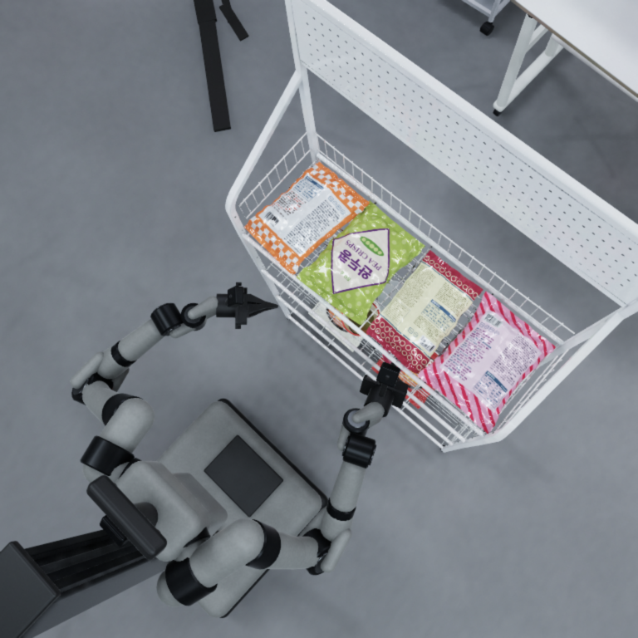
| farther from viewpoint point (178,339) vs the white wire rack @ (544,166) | point (178,339) |
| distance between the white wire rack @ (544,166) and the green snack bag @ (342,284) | 0.58 m |
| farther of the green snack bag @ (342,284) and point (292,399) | point (292,399) |
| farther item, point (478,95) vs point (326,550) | point (478,95) |
